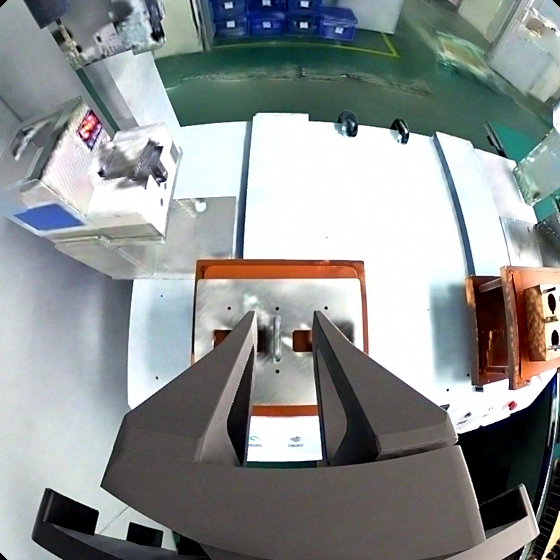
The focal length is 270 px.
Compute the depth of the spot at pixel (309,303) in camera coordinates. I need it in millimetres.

224 millimetres

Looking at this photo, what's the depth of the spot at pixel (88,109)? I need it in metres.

0.208 metres

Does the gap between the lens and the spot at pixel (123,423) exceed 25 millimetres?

yes

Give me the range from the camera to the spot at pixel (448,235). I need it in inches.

19.1 inches

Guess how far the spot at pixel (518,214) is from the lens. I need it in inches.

19.9 inches

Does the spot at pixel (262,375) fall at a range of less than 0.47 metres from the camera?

yes

